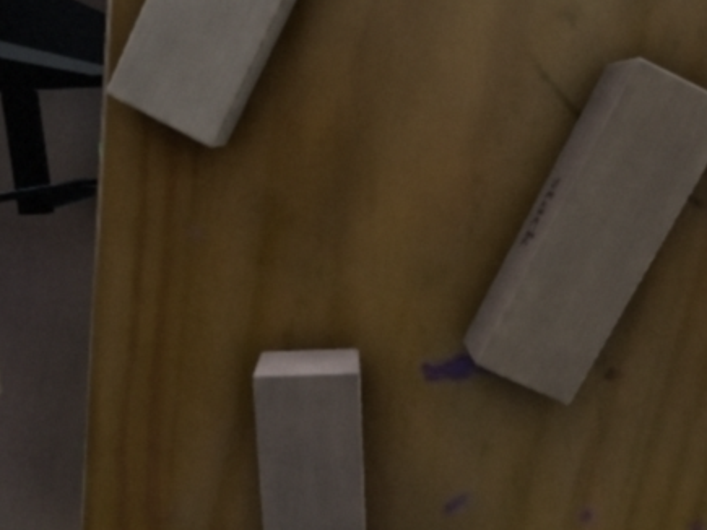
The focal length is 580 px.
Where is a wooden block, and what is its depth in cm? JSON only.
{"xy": [303, 511], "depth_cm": 14.0}
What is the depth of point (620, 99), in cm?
12.2
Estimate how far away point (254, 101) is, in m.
0.136
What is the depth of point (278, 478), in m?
0.138
